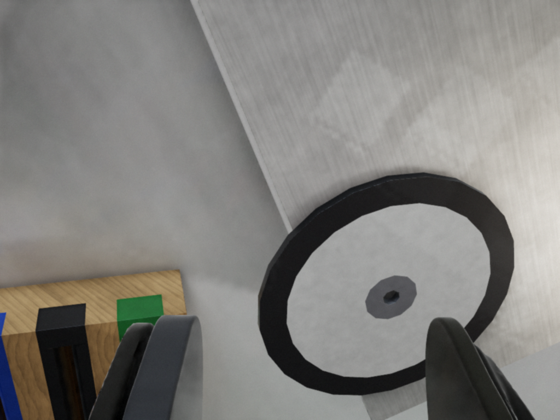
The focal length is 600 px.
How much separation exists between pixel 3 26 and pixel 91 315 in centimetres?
14.7

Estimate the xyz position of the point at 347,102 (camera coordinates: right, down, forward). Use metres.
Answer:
(0.025, -0.039, 0.221)

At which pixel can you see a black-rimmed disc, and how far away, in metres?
(472,267), 0.272 metres

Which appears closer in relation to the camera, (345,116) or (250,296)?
(345,116)

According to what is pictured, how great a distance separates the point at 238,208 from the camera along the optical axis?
1.130 ft

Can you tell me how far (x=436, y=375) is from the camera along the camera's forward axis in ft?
0.39

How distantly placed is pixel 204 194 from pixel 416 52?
15.6 centimetres

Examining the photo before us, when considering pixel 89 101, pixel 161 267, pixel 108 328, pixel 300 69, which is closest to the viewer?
pixel 300 69

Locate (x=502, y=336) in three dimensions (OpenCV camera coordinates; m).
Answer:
(0.113, 0.064, 0.308)

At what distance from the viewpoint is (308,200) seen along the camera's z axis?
238mm

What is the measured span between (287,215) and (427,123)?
6.5 centimetres

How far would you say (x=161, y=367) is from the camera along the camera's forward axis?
0.318 ft

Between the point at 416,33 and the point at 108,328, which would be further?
the point at 108,328

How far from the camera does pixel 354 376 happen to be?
29.0 centimetres

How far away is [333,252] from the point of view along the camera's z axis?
0.25m

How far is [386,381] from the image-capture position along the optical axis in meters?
0.30

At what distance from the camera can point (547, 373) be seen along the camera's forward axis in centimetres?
49.2
